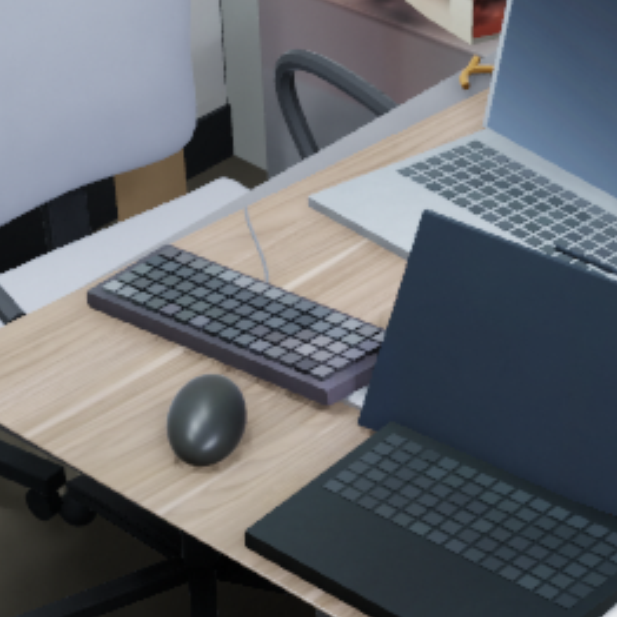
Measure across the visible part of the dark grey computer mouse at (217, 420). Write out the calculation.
Real span ≈ 7.2 cm
Opposite edges: (167, 420), (246, 420)
Apparent span = 246 − 167 = 79 px
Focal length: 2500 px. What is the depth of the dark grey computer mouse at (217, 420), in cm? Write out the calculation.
Depth = focal length × real span / apparent span = 2500 × 7.2 / 79 = 227.8 cm
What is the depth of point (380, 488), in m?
2.18
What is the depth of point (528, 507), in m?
2.16
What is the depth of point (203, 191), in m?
3.29
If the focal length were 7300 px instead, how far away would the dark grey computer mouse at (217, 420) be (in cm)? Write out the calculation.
Depth = focal length × real span / apparent span = 7300 × 7.2 / 79 = 665.3 cm
